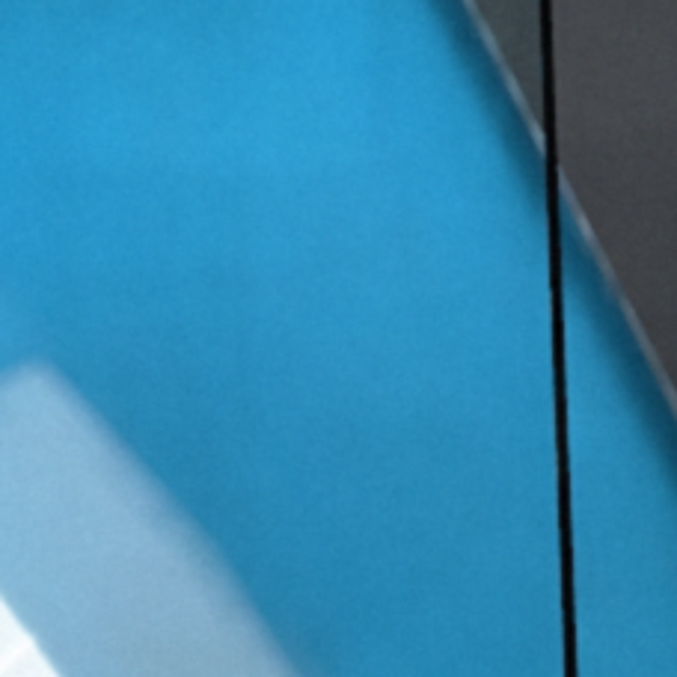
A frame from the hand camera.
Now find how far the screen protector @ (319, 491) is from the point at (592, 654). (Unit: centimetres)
9
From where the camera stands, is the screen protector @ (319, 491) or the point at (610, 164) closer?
screen protector @ (319, 491)
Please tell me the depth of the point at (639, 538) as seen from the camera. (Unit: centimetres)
19
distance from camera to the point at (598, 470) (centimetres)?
19
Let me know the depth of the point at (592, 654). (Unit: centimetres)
18
